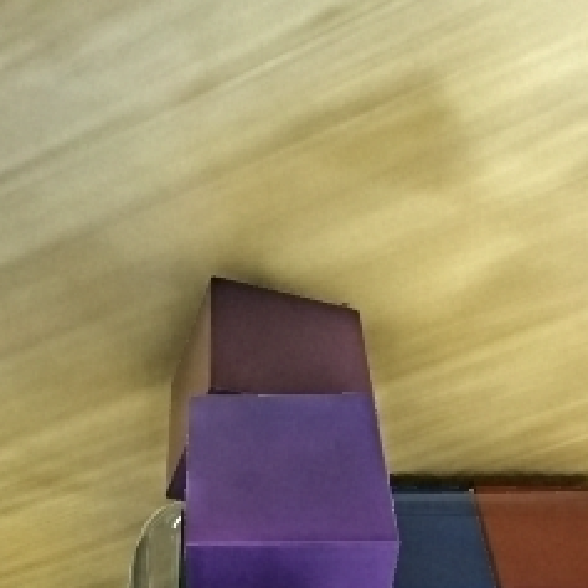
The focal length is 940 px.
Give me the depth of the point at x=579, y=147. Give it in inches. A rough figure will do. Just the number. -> 5
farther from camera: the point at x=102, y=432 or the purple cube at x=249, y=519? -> point at x=102, y=432
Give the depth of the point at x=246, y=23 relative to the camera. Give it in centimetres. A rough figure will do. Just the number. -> 12
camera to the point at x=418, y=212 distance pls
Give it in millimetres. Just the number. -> 145
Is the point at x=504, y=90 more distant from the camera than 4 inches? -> yep
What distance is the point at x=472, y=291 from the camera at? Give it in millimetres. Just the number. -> 155
